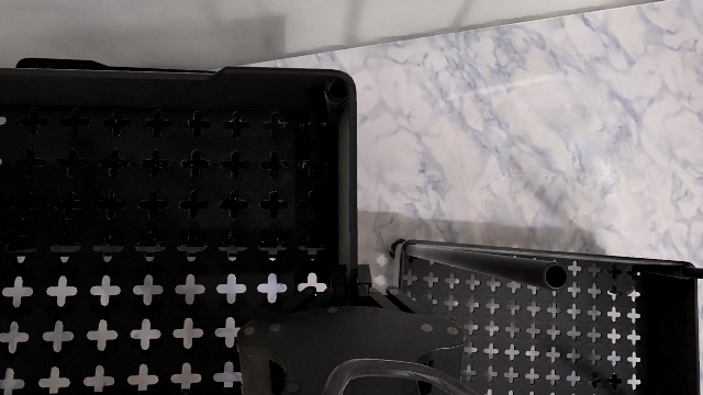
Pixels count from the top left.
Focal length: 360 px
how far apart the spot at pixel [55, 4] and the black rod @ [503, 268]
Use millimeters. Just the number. 458
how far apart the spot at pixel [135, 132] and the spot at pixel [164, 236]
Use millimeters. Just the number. 73
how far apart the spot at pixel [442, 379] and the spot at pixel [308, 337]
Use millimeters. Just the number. 63
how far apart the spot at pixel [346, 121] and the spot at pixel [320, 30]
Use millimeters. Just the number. 329
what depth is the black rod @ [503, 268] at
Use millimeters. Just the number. 178
